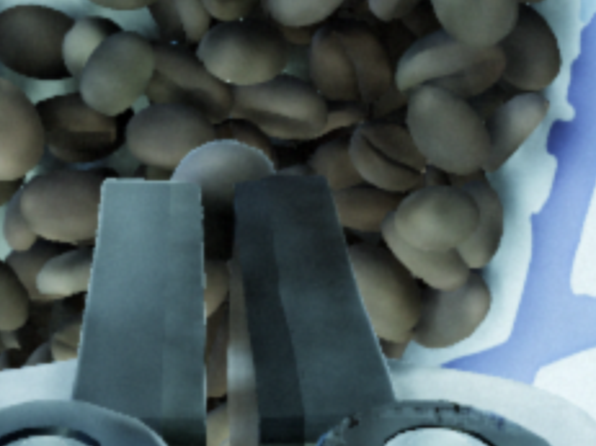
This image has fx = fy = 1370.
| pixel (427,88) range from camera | 13.1 centimeters |
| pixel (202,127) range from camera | 12.9 centimeters |
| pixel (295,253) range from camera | 8.8 centimeters |
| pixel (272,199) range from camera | 9.6 centimeters |
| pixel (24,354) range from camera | 14.1 centimeters |
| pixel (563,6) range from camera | 13.3 centimeters |
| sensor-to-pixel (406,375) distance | 8.0 centimeters |
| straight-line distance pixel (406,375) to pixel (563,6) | 6.4 centimeters |
